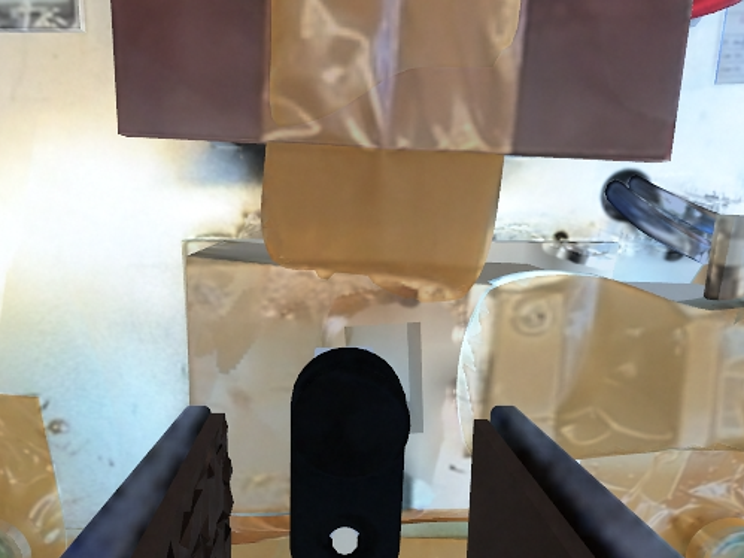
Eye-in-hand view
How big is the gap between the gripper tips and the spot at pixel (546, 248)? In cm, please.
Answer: 12.7
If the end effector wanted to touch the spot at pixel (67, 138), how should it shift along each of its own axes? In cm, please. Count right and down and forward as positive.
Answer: (-8.9, -6.4, 11.0)
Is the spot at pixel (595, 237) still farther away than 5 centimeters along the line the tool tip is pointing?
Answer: yes
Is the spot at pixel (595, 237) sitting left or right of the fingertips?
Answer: right
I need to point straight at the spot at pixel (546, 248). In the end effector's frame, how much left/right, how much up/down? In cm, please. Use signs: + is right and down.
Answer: (7.0, -2.8)
